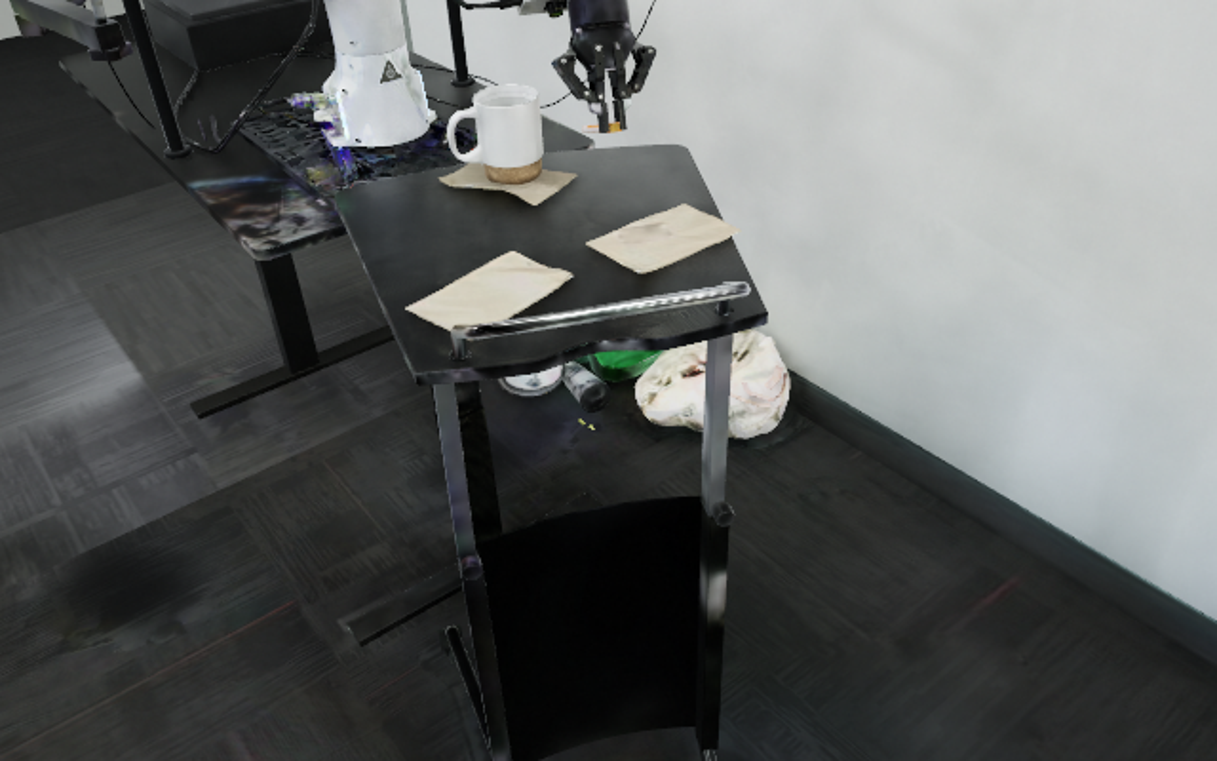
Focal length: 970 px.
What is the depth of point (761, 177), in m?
2.254
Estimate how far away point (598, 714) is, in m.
1.545
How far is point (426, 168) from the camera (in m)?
1.568
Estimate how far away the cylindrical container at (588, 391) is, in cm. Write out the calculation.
Actual size ≈ 15.7 cm
Edges: (561, 371), (606, 405)
Apparent size = √((606 - 561)² + (405 - 371)²) = 56 px
Depth = focal length · actual size / apparent size = 970 · 15.7 / 56 = 271.9 cm
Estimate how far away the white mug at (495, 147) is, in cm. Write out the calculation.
Actual size ≈ 12.8 cm
Edges: (491, 87), (498, 182)
Apparent size = √((498 - 491)² + (182 - 87)²) = 95 px
Depth = focal length · actual size / apparent size = 970 · 12.8 / 95 = 130.7 cm
